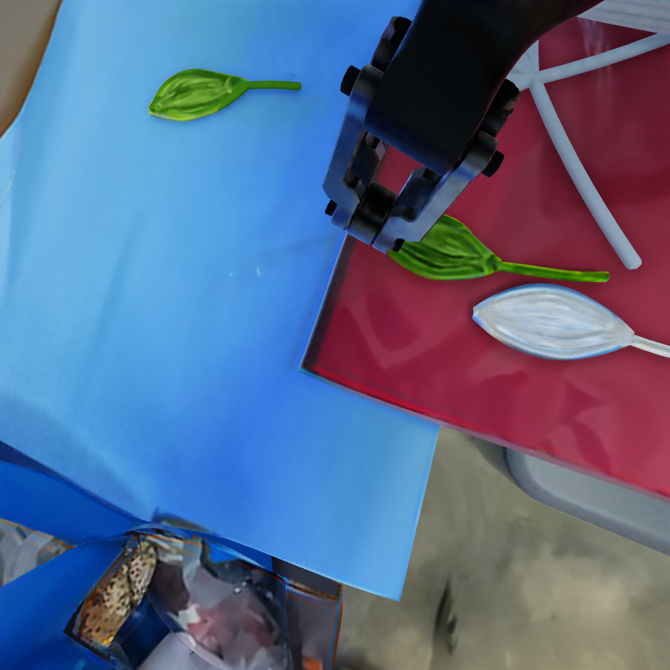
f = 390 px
Q: How far from the white petal near [548, 320] is the green leaf near [196, 93]?
a: 0.159 metres
b: 0.300 metres
A: b
Q: dist the surface at [288, 653] to the surface at [146, 652]?
a: 0.040 metres
b: 0.160 metres
c: 0.321 metres
d: 0.080 metres
A: b
Q: Which is nearest the camera out of the white petal near [548, 320] and the green leaf near [196, 93]?
a: the green leaf
b: the white petal
A: b
Q: Give the 3D distance separating the surface at [219, 271] and the surface at [217, 75].
a: 1.113 metres
b: 0.155 metres
c: 0.299 metres
d: 0.577 metres
A: b
Q: Depth estimate for the surface at [234, 360], please.
a: 0.269 metres
b: 0.410 metres
A: a
